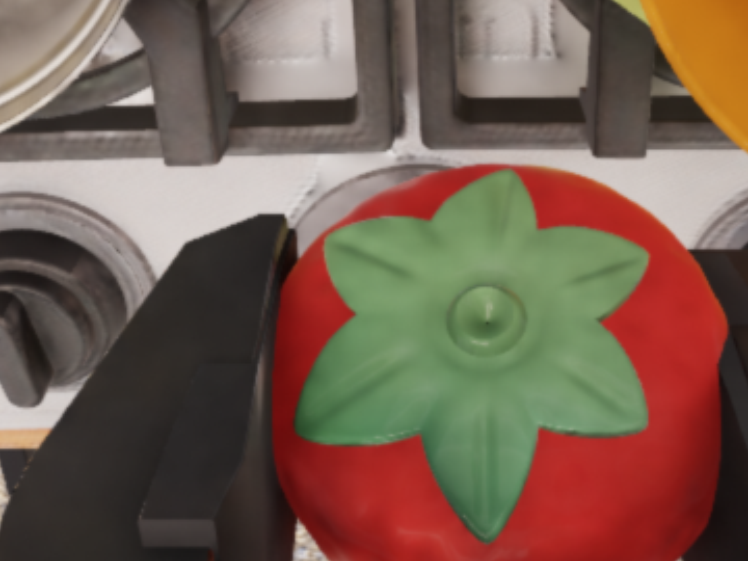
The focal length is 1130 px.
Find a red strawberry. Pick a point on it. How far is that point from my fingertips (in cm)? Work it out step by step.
Where the fingertips would meet: pixel (494, 346), depth ≈ 10.9 cm
Red strawberry: pixel (566, 426), depth ≈ 8.1 cm
Forward = object depth − fingertip depth = 8.1 − 10.9 = -2.8 cm
Right of the fingertips ≈ 0.4 cm
Down from the fingertips ≈ 0.2 cm
Straight-line distance = √(forward² + right² + down²) = √((-2.8)² + 0.4² + 0.2²) = 2.8 cm
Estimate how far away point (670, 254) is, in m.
0.092
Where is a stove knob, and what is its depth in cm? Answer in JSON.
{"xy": [46, 314], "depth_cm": 21.9}
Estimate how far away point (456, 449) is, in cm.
8.1
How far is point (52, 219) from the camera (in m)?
0.223
